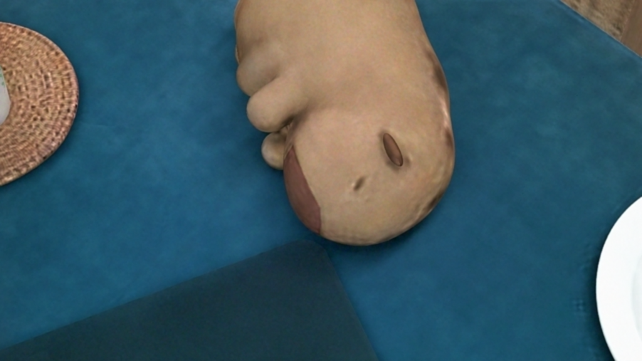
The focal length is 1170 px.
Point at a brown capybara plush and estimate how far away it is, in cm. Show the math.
Position in the image: (364, 92)
Edge pixels: (253, 126), (450, 112)
Size in pixels = √((450 − 253)² + (126 − 112)²) = 197 px
Actual size ≈ 13.0 cm
Distance from the camera = focal length × actual size / size in pixels = 1170 × 13.0 / 197 = 77.2 cm
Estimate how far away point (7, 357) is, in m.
0.77
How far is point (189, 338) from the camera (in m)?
0.77
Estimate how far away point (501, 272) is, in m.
0.80
